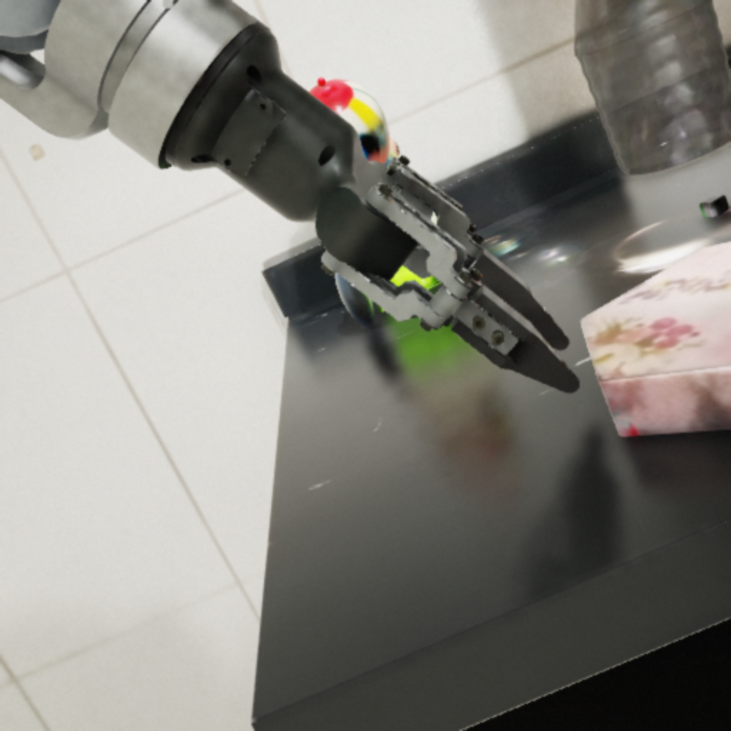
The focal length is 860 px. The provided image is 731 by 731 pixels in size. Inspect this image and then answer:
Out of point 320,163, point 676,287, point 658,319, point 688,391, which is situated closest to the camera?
point 688,391

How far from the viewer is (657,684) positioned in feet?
1.153

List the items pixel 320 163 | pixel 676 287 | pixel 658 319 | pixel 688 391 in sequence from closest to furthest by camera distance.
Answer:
pixel 688 391 < pixel 320 163 < pixel 658 319 < pixel 676 287

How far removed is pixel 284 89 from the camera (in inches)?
13.81

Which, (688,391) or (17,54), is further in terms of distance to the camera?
(17,54)

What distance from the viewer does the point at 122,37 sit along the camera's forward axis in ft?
1.075

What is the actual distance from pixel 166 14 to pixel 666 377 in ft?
0.770

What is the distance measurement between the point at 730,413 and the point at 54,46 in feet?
0.966

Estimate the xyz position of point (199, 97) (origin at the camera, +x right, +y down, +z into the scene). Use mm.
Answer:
(-64, -104, 333)

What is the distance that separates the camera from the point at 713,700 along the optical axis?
355mm

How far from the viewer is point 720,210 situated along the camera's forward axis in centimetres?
56.4

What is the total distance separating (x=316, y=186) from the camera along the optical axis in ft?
1.146

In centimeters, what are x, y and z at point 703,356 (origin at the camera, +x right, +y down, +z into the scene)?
(12.9, -0.4, 32.9)

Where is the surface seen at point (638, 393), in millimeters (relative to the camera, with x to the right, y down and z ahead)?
(108, 11, 341)

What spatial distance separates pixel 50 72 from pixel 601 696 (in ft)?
1.115

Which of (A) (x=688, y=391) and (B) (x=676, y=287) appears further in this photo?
(B) (x=676, y=287)

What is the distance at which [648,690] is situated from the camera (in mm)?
352

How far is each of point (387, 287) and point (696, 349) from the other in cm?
12.4

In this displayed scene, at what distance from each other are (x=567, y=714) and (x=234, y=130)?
27.3 centimetres

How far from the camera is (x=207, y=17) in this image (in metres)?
0.331

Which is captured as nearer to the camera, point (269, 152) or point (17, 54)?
point (269, 152)

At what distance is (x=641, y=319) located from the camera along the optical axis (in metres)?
0.389
